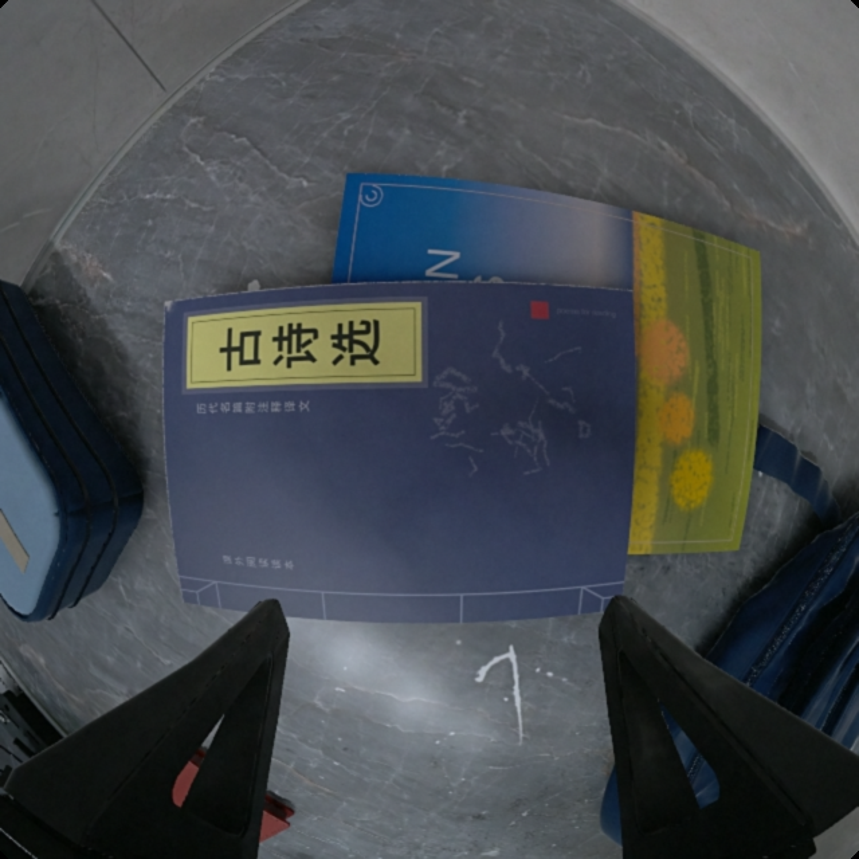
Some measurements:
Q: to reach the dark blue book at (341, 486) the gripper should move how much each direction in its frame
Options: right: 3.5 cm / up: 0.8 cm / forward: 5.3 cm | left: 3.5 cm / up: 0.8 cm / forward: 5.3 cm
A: left: 3.5 cm / up: 0.8 cm / forward: 5.3 cm
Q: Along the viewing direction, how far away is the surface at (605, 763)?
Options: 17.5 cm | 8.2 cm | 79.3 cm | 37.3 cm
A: 17.5 cm
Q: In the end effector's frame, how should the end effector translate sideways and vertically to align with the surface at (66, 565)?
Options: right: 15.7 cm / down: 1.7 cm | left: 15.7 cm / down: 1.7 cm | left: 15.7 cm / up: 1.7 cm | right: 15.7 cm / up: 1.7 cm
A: left: 15.7 cm / down: 1.7 cm
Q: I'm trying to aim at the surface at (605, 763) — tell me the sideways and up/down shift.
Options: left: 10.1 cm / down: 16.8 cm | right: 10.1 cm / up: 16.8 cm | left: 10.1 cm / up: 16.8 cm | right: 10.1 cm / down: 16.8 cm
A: right: 10.1 cm / down: 16.8 cm
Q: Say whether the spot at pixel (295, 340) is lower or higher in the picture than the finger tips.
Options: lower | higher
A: higher
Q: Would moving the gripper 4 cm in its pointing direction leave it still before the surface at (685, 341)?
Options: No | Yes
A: Yes
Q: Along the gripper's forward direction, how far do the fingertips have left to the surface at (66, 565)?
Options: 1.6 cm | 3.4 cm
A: 1.6 cm
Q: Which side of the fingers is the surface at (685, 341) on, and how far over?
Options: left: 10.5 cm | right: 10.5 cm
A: right: 10.5 cm
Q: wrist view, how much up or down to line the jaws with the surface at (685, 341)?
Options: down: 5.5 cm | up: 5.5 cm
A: up: 5.5 cm
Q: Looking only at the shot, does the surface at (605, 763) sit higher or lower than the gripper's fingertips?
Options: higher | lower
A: lower
